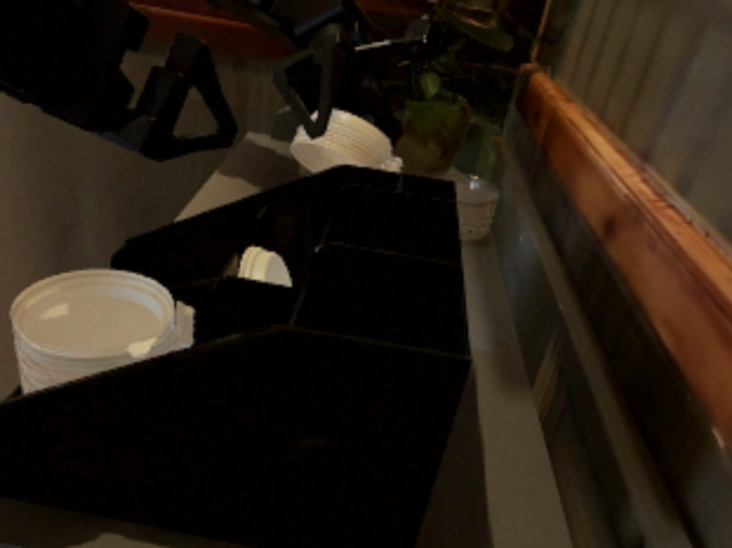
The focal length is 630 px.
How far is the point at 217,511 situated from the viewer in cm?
34.2

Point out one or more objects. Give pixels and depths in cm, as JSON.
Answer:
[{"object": "white lid", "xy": [132, 299], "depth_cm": 41.9}, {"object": "black organizer", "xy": [262, 431], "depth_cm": 31.2}]

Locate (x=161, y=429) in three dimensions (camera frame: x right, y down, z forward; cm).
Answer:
(-10.7, 8.1, 31.7)

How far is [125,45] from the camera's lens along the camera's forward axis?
31.7 centimetres

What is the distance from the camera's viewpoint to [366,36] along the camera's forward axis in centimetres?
62.2

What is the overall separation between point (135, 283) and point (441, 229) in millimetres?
223

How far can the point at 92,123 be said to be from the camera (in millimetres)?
317

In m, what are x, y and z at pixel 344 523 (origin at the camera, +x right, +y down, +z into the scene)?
(-0.013, 0.138, 0.337)

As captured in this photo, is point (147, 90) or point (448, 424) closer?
point (448, 424)

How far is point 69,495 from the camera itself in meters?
0.348

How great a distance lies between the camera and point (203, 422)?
31.2cm

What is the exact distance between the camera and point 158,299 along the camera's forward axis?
1.342ft

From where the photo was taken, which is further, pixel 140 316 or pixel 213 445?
pixel 140 316

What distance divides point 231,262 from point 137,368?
0.468 ft

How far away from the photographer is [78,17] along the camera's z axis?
1.052ft

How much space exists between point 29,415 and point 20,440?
2.2cm

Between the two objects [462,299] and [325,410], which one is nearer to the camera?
[325,410]

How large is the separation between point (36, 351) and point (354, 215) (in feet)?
0.773
